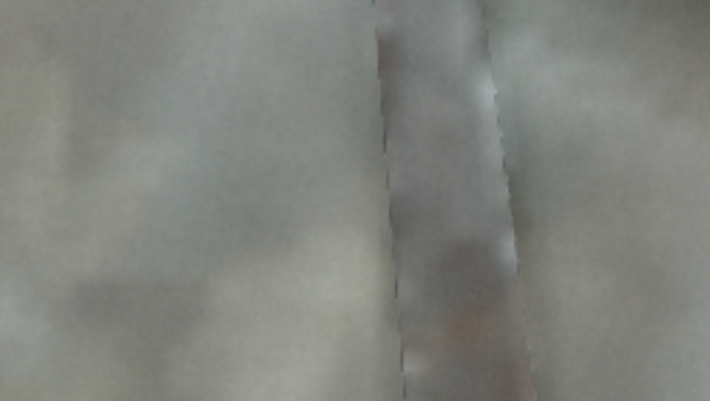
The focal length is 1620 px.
Question: Estimate the true distance between the silver filling spatula at (438, 211) and the spot at pixel (484, 391).
Answer: 23 millimeters

Question: I want to know how far the spot at pixel (387, 143) is from the spot at pixel (413, 246).
Answer: 13 millimeters

Question: Give me the depth of the silver filling spatula at (438, 211).
Answer: 197 millimeters

Question: In this picture, how far from the camera is the spot at pixel (413, 246)?
Answer: 197 millimeters

